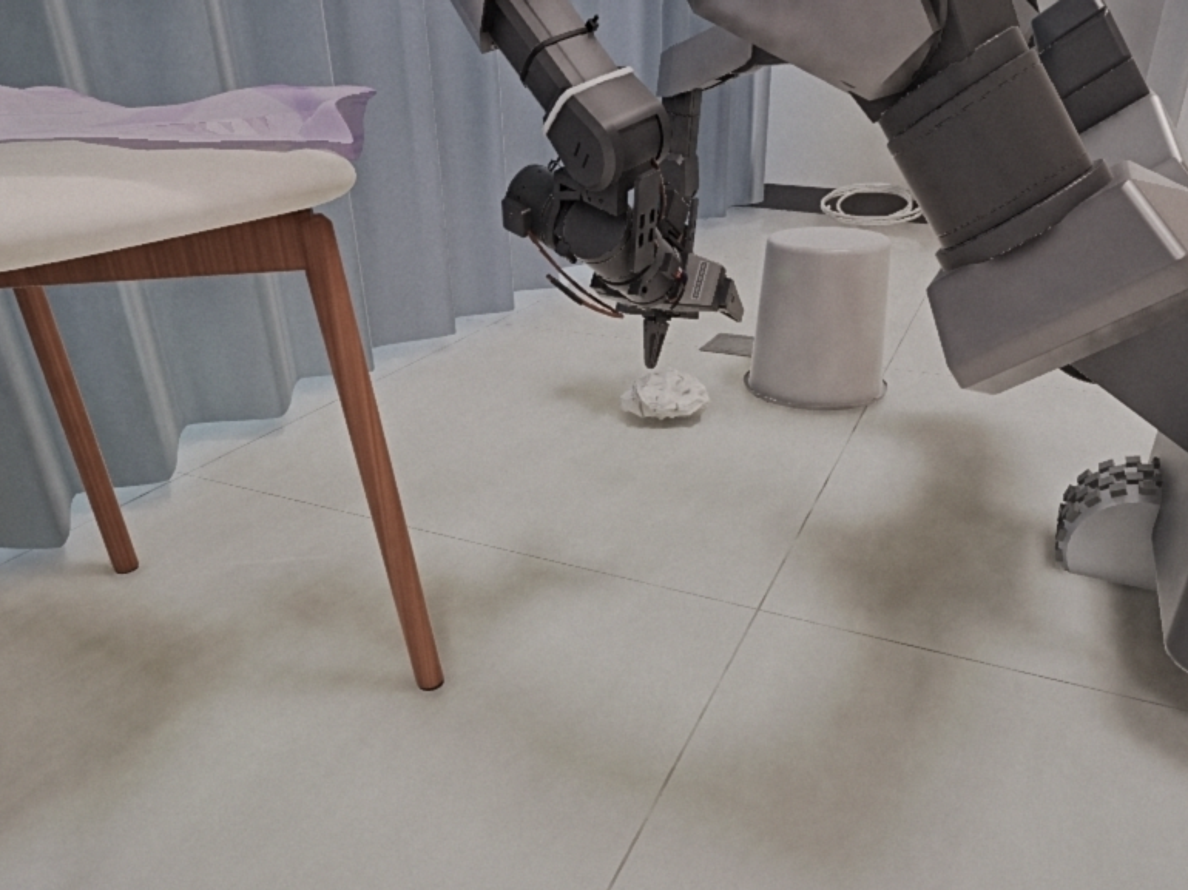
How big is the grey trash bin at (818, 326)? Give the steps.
Real size ≈ 29.2 cm
Edges: (814, 410), (820, 226)
Size in pixels = √((820 - 814)² + (410 - 226)²) = 184 px
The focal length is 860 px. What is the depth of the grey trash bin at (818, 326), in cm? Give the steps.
Depth = focal length · real size / size in pixels = 860 · 29.2 / 184 = 136.5 cm
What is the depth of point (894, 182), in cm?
274.7
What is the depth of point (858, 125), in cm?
275.6
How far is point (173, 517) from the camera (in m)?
1.055
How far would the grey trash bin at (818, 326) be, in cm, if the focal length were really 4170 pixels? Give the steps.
Depth = focal length · real size / size in pixels = 4170 · 29.2 / 184 = 661.8 cm
